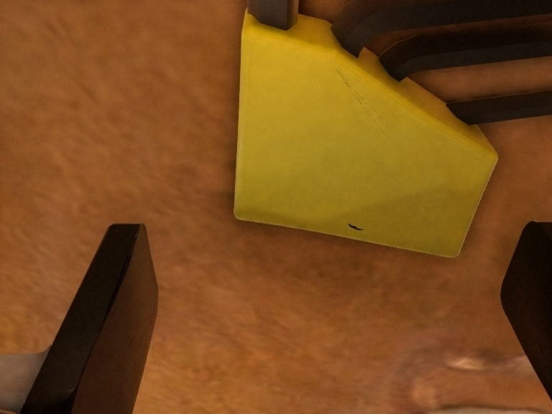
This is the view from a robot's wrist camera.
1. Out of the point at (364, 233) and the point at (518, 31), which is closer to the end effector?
Nearer: the point at (364, 233)
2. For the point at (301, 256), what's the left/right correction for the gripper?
From here, 0.4 cm to the left.
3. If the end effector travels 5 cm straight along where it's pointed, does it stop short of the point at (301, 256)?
Nope
